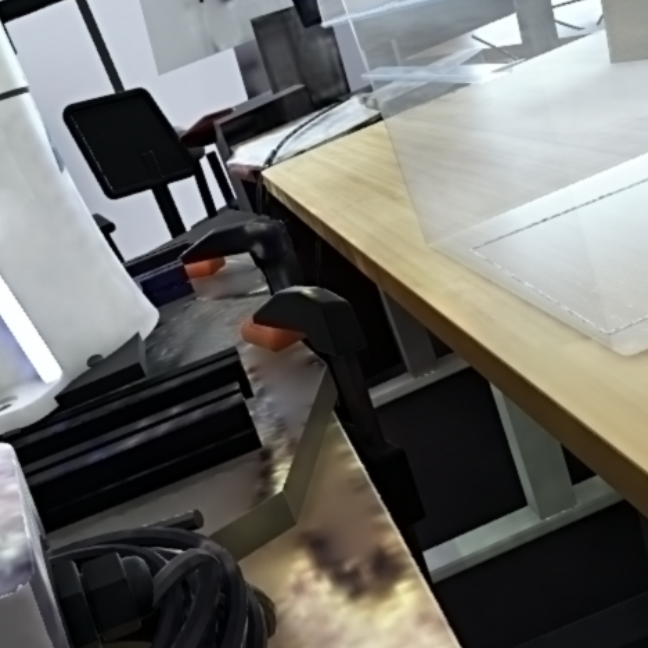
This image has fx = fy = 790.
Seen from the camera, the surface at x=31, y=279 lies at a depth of 0.379 m.
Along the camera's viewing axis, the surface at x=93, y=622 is 0.187 m out.
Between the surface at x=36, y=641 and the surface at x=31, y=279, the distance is 0.259 m.
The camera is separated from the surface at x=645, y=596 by 1.118 m.
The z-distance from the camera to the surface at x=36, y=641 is 0.150 m.
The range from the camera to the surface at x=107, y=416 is 0.357 m.
